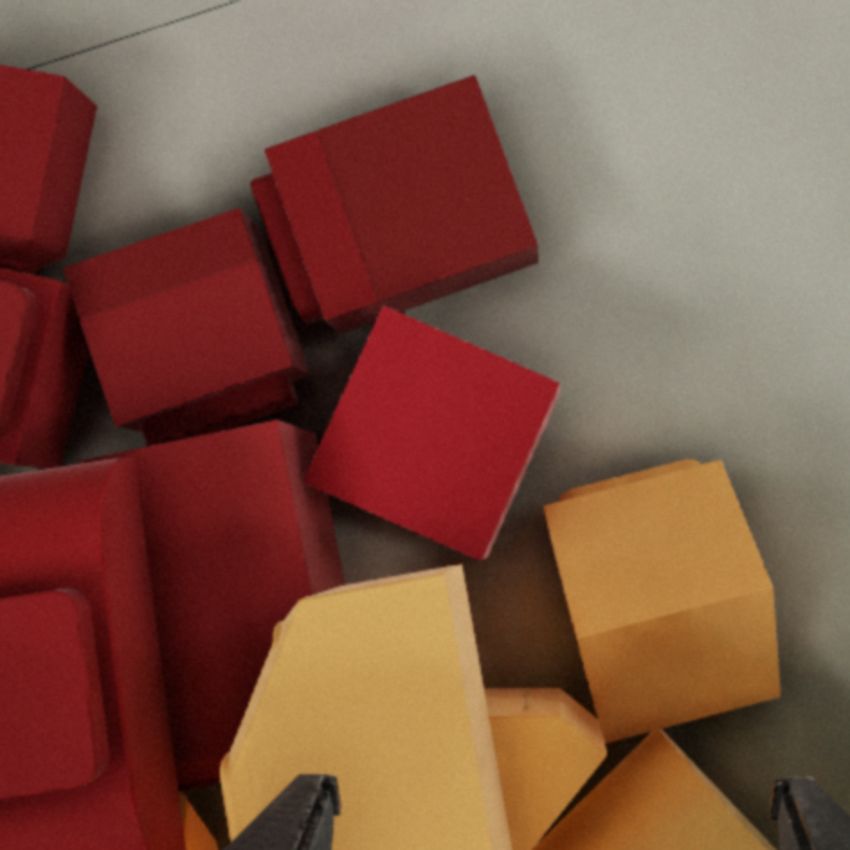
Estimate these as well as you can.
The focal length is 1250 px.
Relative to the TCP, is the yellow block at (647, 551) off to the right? Yes
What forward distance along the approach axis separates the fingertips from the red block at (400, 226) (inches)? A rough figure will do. 4 inches
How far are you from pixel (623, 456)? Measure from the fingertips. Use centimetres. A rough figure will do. 11 centimetres
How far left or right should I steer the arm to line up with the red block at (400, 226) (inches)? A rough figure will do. 1 inch left
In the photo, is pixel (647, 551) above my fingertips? Yes
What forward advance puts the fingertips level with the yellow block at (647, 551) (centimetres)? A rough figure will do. 7 centimetres
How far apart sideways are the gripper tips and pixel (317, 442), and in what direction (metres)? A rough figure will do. 0.04 metres left
